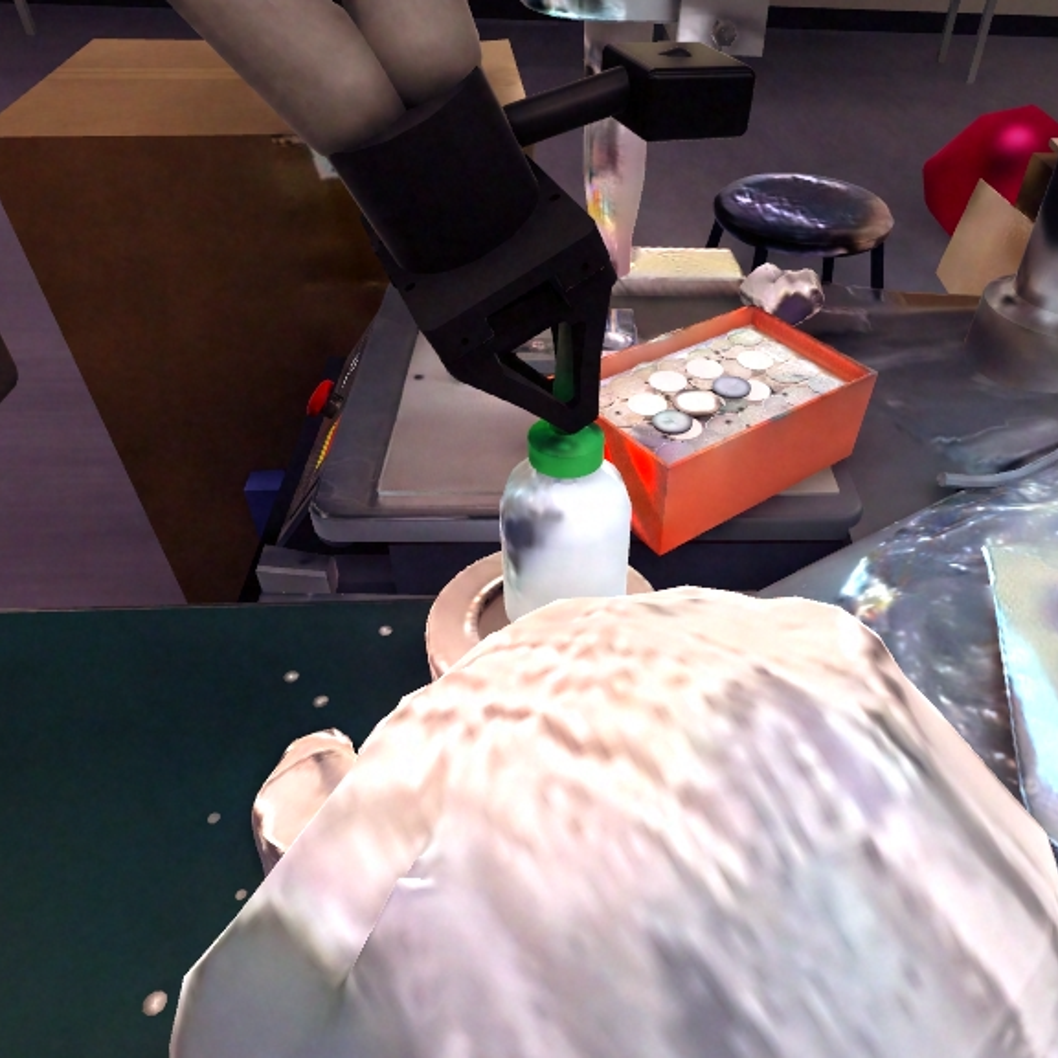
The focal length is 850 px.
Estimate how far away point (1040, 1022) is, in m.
0.241
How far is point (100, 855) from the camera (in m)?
0.408
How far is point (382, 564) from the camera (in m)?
0.631
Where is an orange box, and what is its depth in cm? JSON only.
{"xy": [781, 450], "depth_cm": 55.5}
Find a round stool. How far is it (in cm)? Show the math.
Position in the image: (774, 225)
Opposite edges: (713, 213), (886, 237)
Span in pixels = √((886 - 713)² + (237 - 213)²) = 175 px
Real span ≈ 28.0 cm
Distance = focal length × real span / span in pixels = 850 × 28.0 / 175 = 136.0 cm
